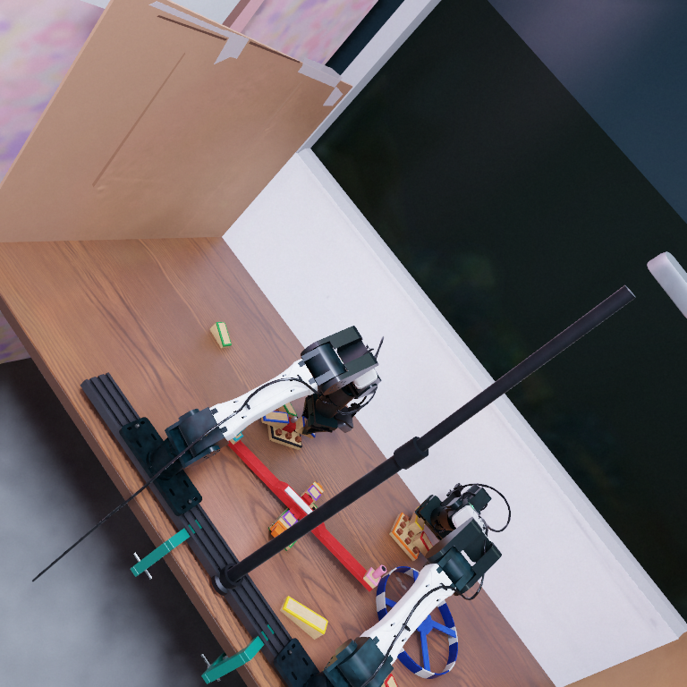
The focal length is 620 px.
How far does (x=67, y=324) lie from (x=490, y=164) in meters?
1.104

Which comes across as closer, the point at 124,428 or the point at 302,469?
the point at 124,428

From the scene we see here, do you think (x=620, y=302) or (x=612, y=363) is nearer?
(x=620, y=302)

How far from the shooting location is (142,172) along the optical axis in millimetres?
1418

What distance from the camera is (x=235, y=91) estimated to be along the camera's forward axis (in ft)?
4.545

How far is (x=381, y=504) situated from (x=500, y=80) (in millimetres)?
1154

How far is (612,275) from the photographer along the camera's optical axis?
1.540m

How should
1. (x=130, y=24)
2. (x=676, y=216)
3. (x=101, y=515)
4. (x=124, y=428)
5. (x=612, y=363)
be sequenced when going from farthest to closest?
(x=101, y=515) > (x=612, y=363) > (x=676, y=216) > (x=124, y=428) > (x=130, y=24)

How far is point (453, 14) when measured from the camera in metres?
1.602

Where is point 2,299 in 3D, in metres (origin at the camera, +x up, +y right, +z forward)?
(0.088, -0.675, 1.226)

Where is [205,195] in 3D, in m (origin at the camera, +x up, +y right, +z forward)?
(0.403, -0.376, 1.689)

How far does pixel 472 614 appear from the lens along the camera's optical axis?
1.668 m

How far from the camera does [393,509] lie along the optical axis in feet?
5.616

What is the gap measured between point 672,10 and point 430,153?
2.127ft

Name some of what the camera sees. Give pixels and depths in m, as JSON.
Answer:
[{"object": "yellow-edged wooden block", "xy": [296, 614], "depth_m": 1.222}, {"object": "orange-bordered plate", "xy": [402, 531], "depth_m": 1.630}, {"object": "flywheel", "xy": [451, 630], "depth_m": 1.521}, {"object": "plank", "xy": [291, 502], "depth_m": 1.378}, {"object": "black-bordered plate", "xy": [276, 432], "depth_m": 1.527}]

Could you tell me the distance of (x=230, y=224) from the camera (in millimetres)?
1944

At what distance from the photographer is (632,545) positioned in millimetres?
1627

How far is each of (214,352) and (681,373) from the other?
1.156 meters
